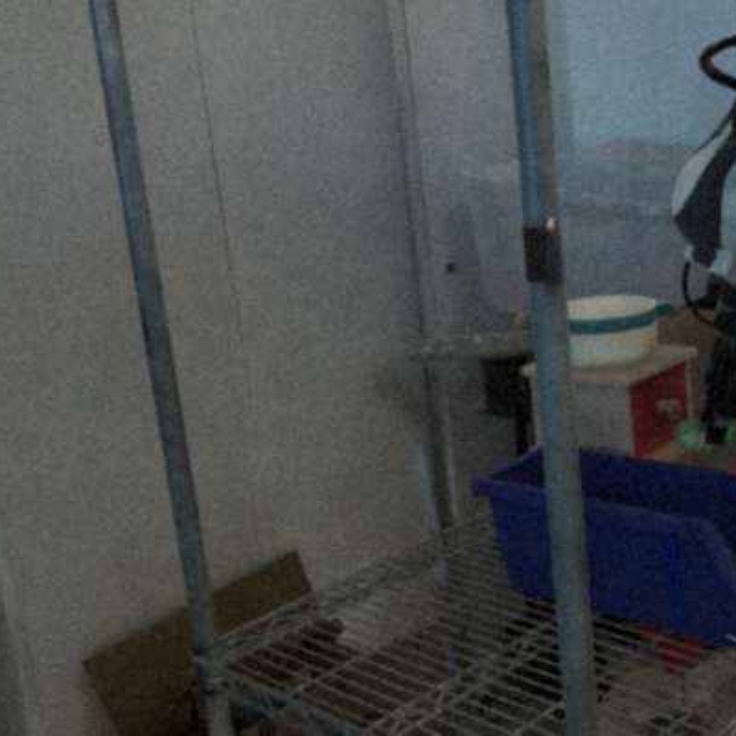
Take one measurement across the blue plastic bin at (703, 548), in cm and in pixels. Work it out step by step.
True size ≈ 17.6 cm
Edges: (689, 636), (717, 469)
Size in pixels = √((717 − 689)² + (636 − 469)²) = 169 px
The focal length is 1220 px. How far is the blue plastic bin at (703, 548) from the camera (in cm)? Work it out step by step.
Distance from the camera = focal length × true size / size in pixels = 1220 × 17.6 / 169 = 127.1 cm
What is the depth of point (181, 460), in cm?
122.9
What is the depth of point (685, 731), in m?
1.66
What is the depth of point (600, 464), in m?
1.37
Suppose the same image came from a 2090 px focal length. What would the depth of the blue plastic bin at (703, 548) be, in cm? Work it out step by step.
Distance from the camera = focal length × true size / size in pixels = 2090 × 17.6 / 169 = 217.7 cm
